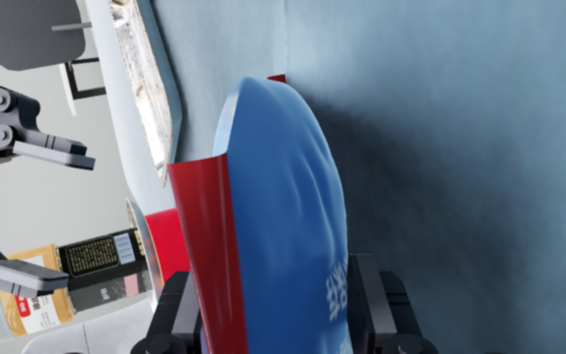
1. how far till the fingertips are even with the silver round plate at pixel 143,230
Approximately 35.9 centimetres
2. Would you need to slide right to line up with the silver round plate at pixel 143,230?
No
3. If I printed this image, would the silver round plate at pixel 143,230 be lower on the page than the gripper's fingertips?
No
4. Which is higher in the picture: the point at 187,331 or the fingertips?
The fingertips
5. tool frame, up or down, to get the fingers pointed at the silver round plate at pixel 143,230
Down
